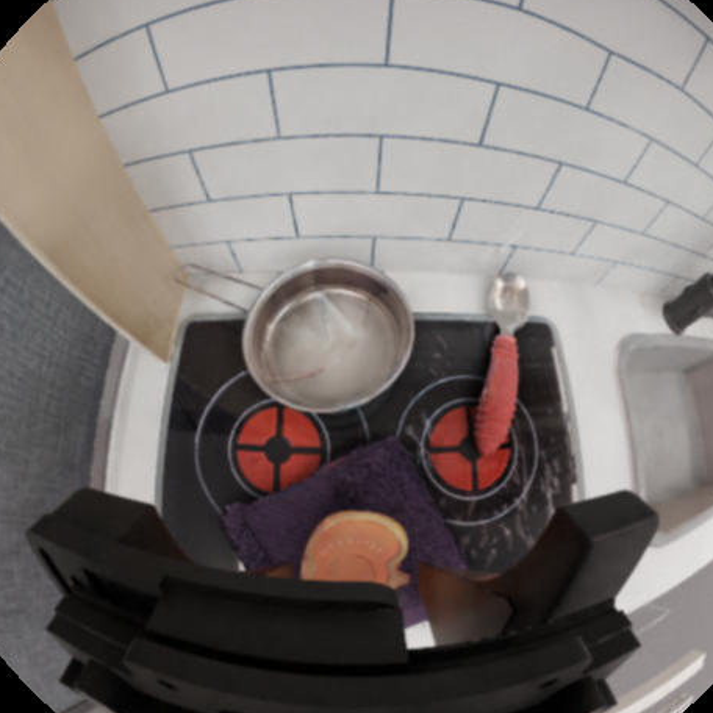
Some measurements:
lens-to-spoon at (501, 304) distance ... 21.8 cm
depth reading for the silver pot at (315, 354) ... 20.4 cm
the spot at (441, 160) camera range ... 14.4 cm
